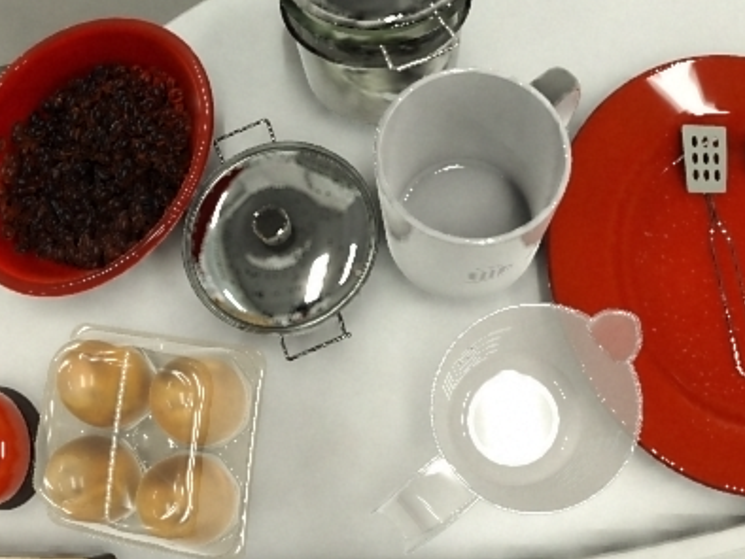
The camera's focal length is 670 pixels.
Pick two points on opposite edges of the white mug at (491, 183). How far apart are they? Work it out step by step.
Physical size ≈ 7.6 cm
Opposite edges: (376, 183), (566, 183)
Size in pixels = 566 - 376 = 190 px
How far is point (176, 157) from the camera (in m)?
0.339
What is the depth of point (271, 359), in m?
0.336
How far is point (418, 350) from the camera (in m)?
0.341
